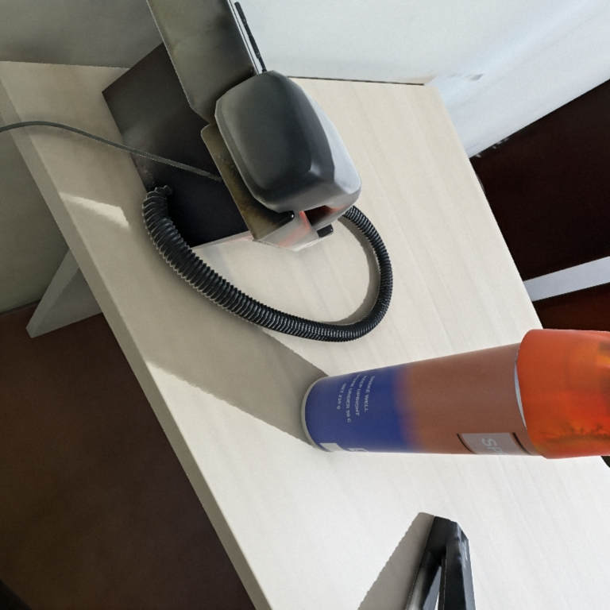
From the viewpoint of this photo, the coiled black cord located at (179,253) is 24 cm away.
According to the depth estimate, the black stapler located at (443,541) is 32 cm from the camera.
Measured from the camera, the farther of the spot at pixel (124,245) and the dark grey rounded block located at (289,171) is the spot at pixel (124,245).
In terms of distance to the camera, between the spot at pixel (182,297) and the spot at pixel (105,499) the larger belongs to the spot at pixel (105,499).
